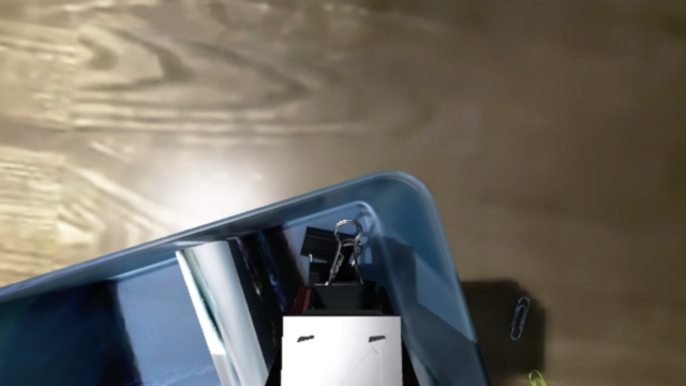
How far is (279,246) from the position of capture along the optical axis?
0.213m

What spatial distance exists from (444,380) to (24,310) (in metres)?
0.217

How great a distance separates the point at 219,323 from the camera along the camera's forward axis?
0.127 metres

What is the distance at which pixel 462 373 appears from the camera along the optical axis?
0.149 metres

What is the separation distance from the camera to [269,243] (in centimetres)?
21.2

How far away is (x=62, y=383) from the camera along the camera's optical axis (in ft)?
0.546

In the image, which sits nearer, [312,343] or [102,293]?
[312,343]

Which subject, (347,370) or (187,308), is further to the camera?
(187,308)

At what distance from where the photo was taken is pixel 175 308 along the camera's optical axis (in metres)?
0.205

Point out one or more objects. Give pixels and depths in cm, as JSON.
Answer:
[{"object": "binder clip", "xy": [334, 297], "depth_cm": 17.0}]

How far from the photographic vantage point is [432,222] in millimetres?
133

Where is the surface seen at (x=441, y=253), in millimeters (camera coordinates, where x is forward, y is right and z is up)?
(134, 41, -26)

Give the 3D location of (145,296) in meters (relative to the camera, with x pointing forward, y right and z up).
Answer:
(0.203, -0.127, -0.067)

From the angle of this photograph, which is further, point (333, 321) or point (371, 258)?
point (371, 258)

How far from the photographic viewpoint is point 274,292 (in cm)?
21.2

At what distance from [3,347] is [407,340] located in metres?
0.215

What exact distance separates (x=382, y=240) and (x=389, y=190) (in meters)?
0.063

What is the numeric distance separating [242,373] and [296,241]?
93 mm
